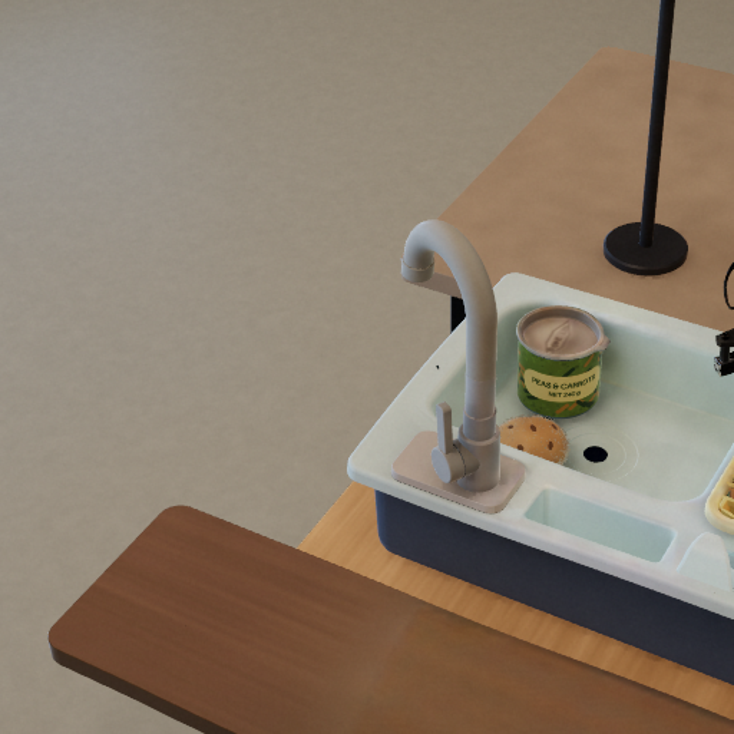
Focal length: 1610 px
Prompt: Please compare the spot at pixel (508,247) and the spot at pixel (447,546) and say which is nearer to the camera.
Response: the spot at pixel (447,546)

Prompt: The spot at pixel (731,377) is how far from the camera? I need it in inches.
Response: 46.7 in

Prompt: What is the direct line distance between the green can near (566,386) and the grey faucet near (463,462)? I need it in inches.
Response: 7.1 in

Prompt: What depth would a depth sensor at the camera report for the grey faucet near (463,462)? I need it in inches.
Response: 41.1 in

Prompt: What depth does the camera see the green can near (566,386) at? I need it in inches.
Response: 47.1 in

Prompt: If I drew a straight line from the spot at pixel (508,247) to the spot at pixel (115,597), how long would it be? I need it in inches.
Response: 24.3 in

